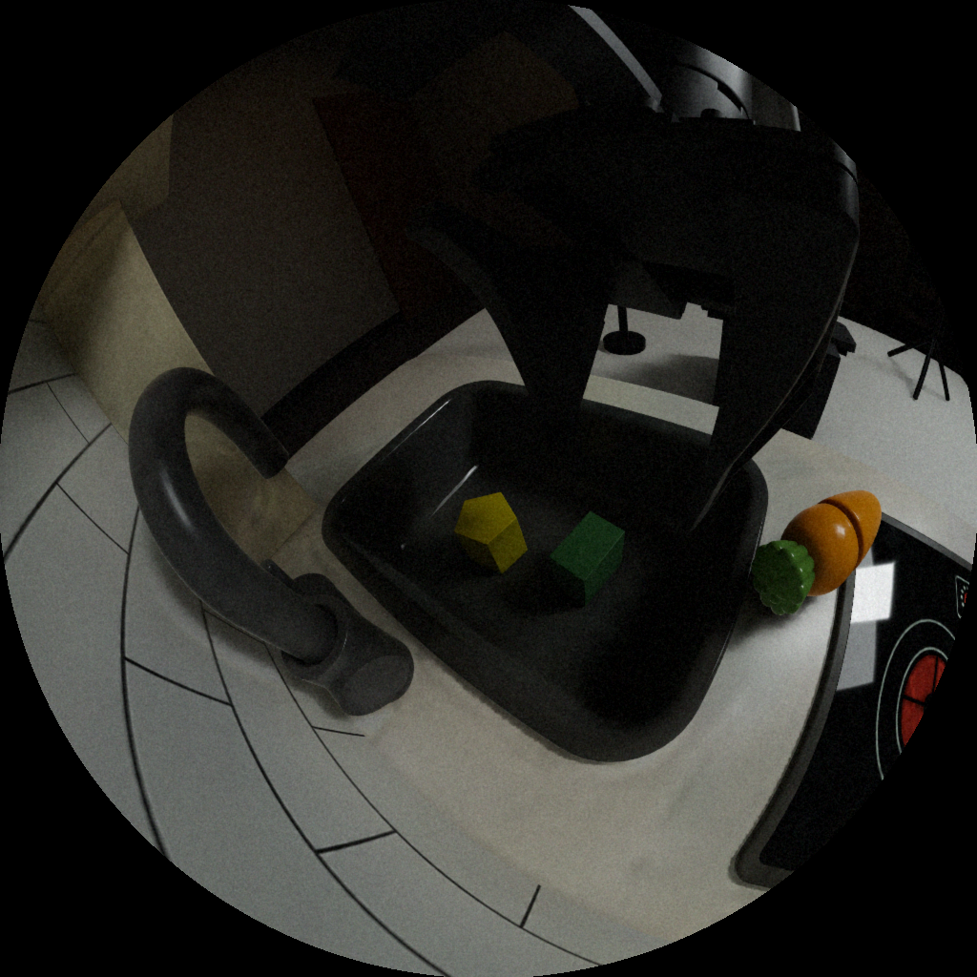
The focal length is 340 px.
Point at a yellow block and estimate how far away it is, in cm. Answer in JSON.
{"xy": [474, 530], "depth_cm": 20.6}
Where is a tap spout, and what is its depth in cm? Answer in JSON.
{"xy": [167, 509], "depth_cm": 5.7}
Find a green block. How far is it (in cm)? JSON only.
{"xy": [570, 560], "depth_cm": 17.7}
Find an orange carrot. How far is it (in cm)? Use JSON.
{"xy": [830, 556], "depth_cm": 7.8}
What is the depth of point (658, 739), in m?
0.085
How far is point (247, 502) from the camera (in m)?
0.184
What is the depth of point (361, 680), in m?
0.099
